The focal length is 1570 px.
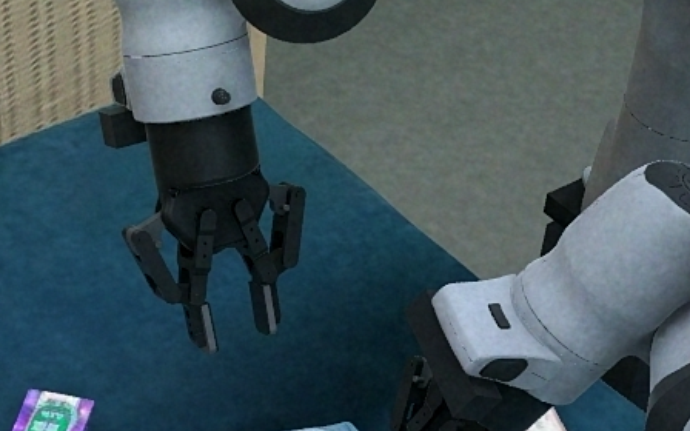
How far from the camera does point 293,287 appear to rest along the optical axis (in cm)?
141.5

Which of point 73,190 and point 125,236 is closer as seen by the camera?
point 125,236

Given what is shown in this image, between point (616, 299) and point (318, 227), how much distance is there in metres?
0.51

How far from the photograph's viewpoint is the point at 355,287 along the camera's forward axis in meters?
1.42

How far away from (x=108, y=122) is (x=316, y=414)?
32.7 centimetres

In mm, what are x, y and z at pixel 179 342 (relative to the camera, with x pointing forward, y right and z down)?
(1348, -143, 110)

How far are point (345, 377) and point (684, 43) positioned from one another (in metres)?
0.40

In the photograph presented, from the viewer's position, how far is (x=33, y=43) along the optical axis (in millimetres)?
2041

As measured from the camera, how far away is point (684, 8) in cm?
134.1

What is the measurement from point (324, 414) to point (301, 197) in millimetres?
252

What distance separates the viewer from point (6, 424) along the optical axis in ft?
4.13

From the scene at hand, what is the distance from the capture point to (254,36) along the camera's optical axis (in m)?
2.33

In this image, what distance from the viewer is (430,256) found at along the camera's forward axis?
1464 mm

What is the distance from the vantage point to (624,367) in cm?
150.0

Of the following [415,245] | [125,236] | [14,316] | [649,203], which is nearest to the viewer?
[649,203]

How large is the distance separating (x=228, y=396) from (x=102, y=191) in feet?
0.96

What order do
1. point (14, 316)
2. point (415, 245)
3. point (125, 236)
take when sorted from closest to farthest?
1. point (125, 236)
2. point (14, 316)
3. point (415, 245)

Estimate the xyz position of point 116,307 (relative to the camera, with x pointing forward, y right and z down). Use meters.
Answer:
(1.375, -0.202, 0.081)

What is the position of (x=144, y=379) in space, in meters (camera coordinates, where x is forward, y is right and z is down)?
(1.310, -0.168, 0.138)

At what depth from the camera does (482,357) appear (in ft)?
3.36

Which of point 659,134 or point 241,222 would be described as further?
point 659,134

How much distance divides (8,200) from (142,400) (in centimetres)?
29.2
